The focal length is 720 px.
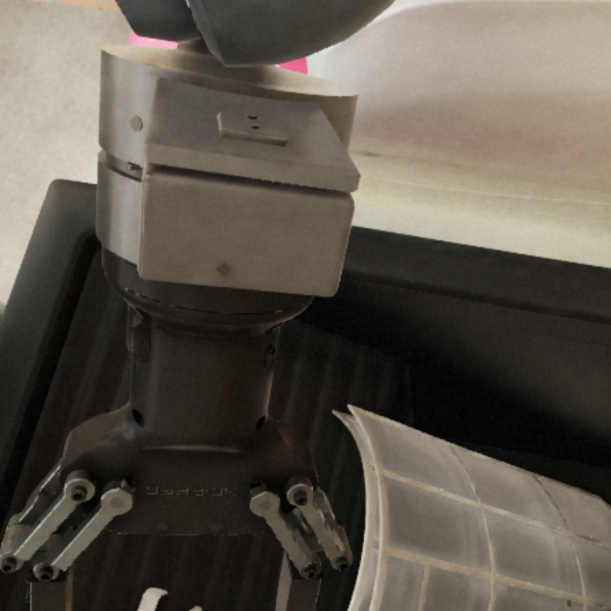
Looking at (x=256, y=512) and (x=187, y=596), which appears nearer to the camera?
(x=256, y=512)

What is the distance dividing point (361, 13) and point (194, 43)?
3.02 inches

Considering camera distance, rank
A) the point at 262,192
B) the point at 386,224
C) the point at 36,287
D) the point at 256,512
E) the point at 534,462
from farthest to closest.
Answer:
the point at 534,462 → the point at 386,224 → the point at 36,287 → the point at 256,512 → the point at 262,192

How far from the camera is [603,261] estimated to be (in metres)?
0.496

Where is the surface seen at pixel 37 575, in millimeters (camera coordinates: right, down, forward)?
(-98, 99, 263)

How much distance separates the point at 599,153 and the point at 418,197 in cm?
11.7

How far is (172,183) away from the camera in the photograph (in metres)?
0.139

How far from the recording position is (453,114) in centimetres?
39.7

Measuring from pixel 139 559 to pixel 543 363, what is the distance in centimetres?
30.2

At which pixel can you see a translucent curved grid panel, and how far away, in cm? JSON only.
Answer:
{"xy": [516, 569], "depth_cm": 48.2}

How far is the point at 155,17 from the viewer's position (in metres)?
0.193

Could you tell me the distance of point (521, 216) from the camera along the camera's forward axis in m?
0.462

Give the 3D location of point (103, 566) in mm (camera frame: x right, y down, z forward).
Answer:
(-128, 167, 454)

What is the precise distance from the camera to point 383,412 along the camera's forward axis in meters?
0.538

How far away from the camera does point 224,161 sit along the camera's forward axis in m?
0.140

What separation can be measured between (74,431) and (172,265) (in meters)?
0.144

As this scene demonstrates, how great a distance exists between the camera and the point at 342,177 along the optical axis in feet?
0.472

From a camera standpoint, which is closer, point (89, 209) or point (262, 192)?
point (262, 192)
